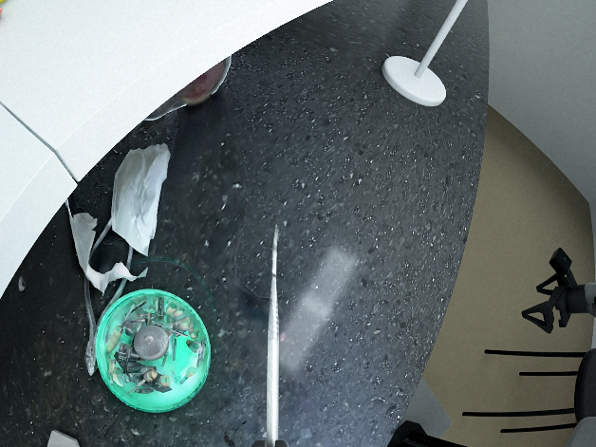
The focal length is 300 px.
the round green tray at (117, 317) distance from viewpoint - 24 centimetres
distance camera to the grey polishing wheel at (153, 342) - 22 centimetres
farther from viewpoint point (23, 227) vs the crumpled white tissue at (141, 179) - the crumpled white tissue at (141, 179)
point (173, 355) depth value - 24 centimetres
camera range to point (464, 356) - 119 centimetres
